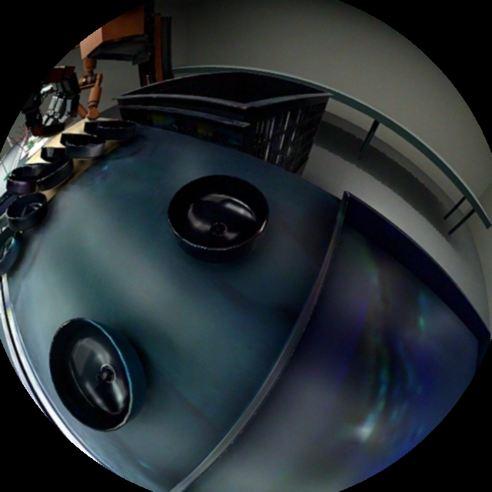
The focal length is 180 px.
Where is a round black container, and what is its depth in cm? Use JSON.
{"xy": [207, 211], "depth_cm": 15.9}
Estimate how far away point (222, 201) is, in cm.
16.3
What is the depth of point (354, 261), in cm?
14.8
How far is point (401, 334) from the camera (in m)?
0.112
